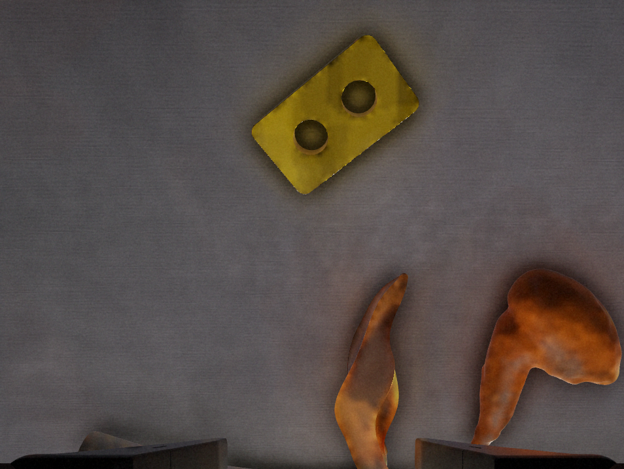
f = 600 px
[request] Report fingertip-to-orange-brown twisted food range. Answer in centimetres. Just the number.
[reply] 3.1
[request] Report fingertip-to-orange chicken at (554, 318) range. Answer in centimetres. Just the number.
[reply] 9.1
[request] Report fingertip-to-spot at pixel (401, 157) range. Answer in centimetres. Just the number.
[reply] 10.2
